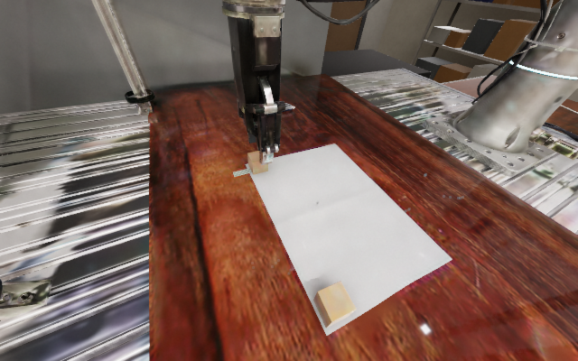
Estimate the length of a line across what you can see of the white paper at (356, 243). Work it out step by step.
Actual size: about 28.8 cm
Endpoints: (300, 151), (388, 296)
Size in the image = sqrt((388 - 300)^2 + (296 - 151)^2) = 170 px
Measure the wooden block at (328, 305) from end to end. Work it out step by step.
Actual size: about 3.8 cm
Endpoints: (318, 311), (348, 295)
Size in the image = sqrt((348 - 318)^2 + (311 - 295)^2) = 34 px
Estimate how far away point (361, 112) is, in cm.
59.2
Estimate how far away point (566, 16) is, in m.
0.35
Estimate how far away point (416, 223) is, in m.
0.33
